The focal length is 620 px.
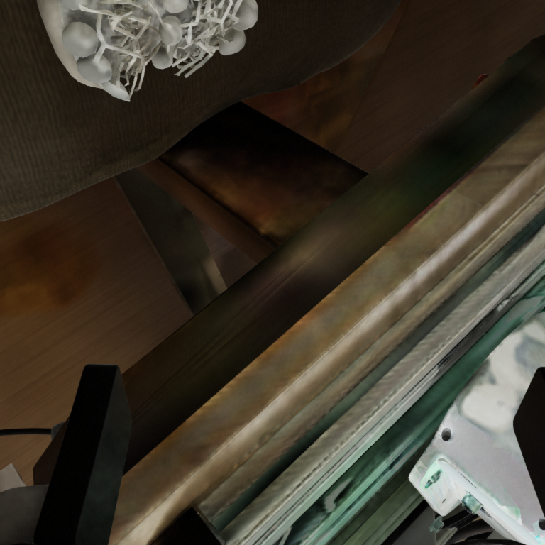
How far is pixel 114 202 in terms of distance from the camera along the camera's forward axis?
1.135 meters

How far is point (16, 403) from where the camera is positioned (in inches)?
48.49

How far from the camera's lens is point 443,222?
0.423 m

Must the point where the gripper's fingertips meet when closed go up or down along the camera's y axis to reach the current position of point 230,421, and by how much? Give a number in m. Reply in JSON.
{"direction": "down", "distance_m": 0.071}

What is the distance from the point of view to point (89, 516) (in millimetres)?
107

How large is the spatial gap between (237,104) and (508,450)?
380 millimetres

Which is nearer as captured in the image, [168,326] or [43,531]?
[43,531]

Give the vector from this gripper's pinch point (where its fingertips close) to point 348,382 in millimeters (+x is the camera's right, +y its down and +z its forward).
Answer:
(38, 54, 260)

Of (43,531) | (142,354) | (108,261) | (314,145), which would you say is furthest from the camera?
(142,354)

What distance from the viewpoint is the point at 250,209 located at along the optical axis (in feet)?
1.612

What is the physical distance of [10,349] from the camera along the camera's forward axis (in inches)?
45.34

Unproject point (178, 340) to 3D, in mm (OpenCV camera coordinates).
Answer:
(-65, 47, 425)

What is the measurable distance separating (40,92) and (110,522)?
374mm

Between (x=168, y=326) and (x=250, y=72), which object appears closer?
(x=250, y=72)

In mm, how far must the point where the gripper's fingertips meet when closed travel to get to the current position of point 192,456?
242

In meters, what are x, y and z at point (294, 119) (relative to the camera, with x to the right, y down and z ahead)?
(0.048, -0.331, 1.336)

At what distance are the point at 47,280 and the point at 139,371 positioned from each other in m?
0.781

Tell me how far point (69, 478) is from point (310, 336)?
29.1 cm

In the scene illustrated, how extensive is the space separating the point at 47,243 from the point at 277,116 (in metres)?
0.537

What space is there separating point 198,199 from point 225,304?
0.143 metres

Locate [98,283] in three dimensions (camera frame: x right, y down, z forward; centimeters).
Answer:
(-34.2, 2.2, 121.0)

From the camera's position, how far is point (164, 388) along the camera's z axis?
1.324 feet

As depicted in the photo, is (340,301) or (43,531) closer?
(43,531)

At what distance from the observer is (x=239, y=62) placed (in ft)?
1.714

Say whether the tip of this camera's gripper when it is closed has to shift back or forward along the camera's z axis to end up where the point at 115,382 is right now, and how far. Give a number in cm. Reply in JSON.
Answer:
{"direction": "back", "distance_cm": 2.0}

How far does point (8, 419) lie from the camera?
4.066 feet

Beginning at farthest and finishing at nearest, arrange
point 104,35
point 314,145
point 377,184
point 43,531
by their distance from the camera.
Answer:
1. point 314,145
2. point 377,184
3. point 104,35
4. point 43,531
